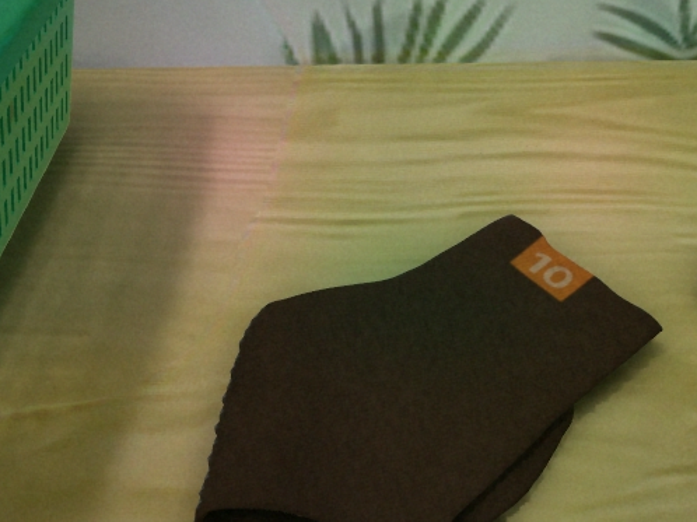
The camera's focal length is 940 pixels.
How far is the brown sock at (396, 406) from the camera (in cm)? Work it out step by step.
Actual span: about 15.2 cm
Edges: (204, 477), (649, 313)
Apparent span = sqrt((649 - 204)^2 + (477 - 313)^2) = 474 px
Distance = focal length * actual span / apparent span = 940 * 15.2 / 474 = 30.1 cm
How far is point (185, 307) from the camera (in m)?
0.335
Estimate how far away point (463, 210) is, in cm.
38.3
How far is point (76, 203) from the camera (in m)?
0.384
